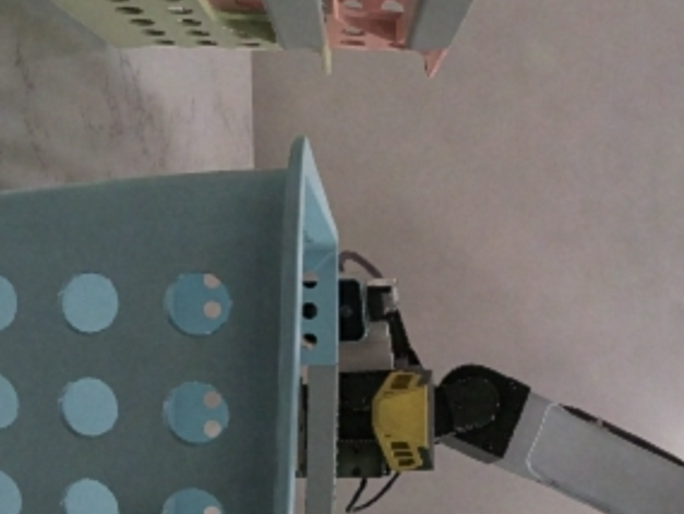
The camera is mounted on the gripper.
viewer distance to the surface at (553, 207): 79.7cm
the surface at (90, 495) range from camera: 25.2cm
the surface at (188, 337) depth (from camera): 10.2cm
more distant: the surface at (502, 277) or the surface at (164, 22): The surface at (502, 277)
measured distance the surface at (188, 337) to the surface at (553, 207): 73.8cm
the surface at (550, 471) depth (from camera): 54.7cm
depth reading for the surface at (500, 351): 81.8cm
